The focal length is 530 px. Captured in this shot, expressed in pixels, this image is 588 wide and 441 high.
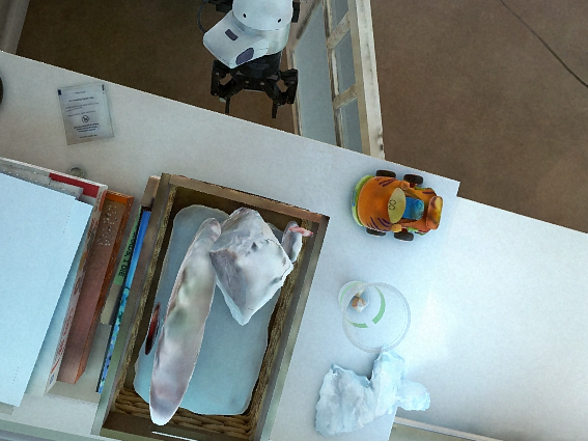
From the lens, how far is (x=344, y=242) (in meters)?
0.790

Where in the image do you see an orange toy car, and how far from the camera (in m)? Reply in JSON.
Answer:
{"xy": [383, 202], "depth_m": 0.732}

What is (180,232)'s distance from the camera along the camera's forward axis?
60.3 cm

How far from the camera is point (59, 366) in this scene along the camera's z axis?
2.269 ft

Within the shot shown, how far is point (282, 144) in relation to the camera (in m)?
0.767

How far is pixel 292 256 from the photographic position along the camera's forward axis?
556 millimetres

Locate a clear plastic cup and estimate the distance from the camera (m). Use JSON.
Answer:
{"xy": [381, 319], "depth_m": 0.757}

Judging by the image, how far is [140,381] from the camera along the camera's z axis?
60.8 cm

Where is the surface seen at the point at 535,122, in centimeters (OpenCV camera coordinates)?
(90.4, -36.6, 197.4)

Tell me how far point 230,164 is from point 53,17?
4.371ft

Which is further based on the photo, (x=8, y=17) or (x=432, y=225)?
(x=8, y=17)

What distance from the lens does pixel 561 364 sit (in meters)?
1.082

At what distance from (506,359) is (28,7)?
5.738 feet

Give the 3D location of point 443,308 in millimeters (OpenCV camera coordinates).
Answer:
(292, 172, 1042)

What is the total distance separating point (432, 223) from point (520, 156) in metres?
1.416

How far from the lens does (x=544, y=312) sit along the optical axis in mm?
1070

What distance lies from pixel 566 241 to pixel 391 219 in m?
0.529

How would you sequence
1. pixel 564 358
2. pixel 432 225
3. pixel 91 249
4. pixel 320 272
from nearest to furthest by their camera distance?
pixel 91 249, pixel 432 225, pixel 320 272, pixel 564 358

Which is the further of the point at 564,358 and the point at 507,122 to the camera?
the point at 507,122
